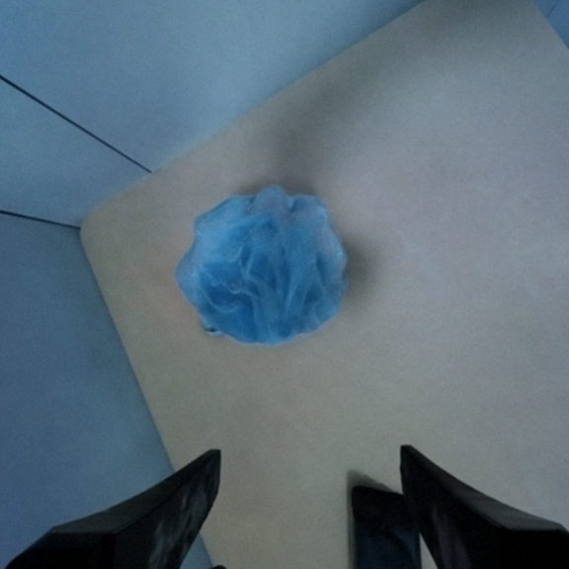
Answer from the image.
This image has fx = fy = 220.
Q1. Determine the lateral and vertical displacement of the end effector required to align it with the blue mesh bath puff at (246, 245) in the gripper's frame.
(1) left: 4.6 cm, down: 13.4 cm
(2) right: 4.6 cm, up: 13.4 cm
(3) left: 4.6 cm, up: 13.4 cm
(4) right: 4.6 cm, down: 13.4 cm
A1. 3

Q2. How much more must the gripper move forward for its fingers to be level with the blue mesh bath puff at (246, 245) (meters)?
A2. 0.017 m

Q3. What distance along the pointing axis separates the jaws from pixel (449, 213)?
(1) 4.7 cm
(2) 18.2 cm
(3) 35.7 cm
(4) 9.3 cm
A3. 4

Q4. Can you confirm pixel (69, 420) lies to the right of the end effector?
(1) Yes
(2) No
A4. 2

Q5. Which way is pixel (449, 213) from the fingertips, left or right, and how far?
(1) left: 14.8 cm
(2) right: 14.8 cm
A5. 2

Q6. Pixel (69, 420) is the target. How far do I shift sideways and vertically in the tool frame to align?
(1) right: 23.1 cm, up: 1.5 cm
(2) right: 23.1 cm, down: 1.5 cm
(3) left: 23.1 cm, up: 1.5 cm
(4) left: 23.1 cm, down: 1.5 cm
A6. 4

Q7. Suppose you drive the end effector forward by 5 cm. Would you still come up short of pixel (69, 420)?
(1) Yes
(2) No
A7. 1

